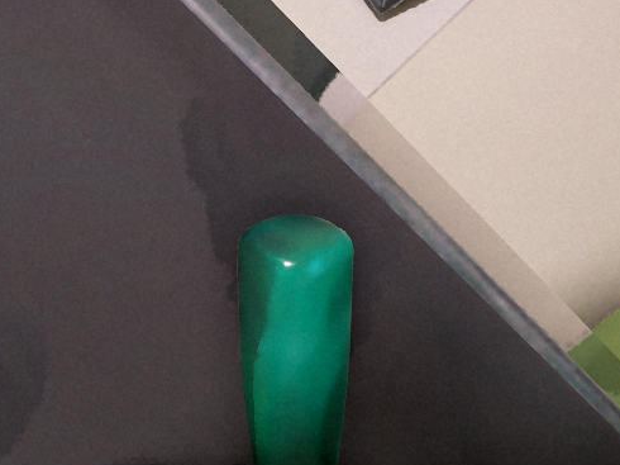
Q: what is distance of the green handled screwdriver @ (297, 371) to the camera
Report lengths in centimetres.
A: 13.8 cm or so.
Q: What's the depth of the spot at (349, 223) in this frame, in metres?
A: The camera is 0.159 m from the spot at (349, 223).
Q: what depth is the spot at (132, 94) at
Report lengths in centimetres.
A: 14.9 cm.
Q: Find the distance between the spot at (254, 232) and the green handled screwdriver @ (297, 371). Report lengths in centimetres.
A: Looks like 2.7 cm.
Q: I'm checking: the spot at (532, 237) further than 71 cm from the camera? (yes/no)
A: yes
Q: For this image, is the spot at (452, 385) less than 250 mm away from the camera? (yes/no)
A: yes
